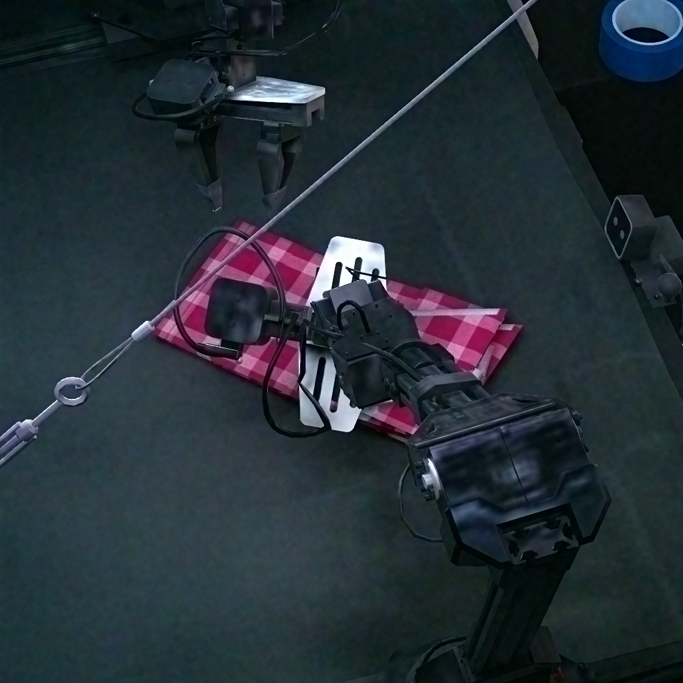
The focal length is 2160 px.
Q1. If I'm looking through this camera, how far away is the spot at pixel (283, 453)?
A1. 1.88 m

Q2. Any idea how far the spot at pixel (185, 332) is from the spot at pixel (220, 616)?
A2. 0.26 m

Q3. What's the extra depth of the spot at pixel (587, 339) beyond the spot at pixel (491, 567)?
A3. 0.64 m

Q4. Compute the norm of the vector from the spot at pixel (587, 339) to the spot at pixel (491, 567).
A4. 0.67 m

